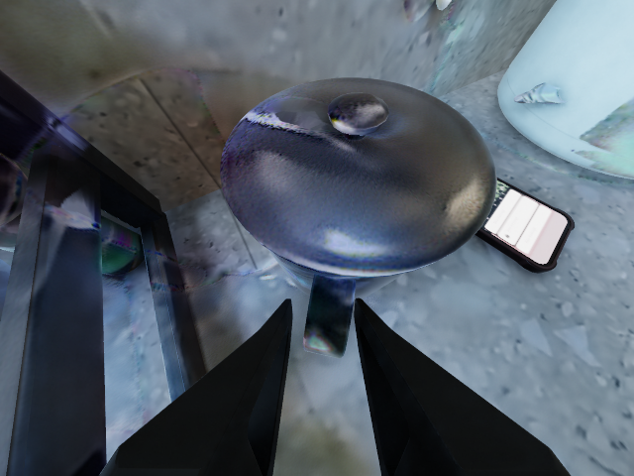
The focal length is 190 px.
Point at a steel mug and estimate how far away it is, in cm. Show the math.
Position in the image: (326, 310)
Edge pixels: (322, 354), (336, 274)
Apparent size = sqrt((336 - 322)**2 + (354 - 274)**2) = 81 px
Physical size ~ 3.4 cm
Distance = focal length * physical size / apparent size = 190 * 3.4 / 81 = 8.0 cm
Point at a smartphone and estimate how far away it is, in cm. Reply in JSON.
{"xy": [540, 243], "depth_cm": 18.3}
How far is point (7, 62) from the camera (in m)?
0.10
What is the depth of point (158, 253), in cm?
17.1
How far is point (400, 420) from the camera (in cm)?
7.3
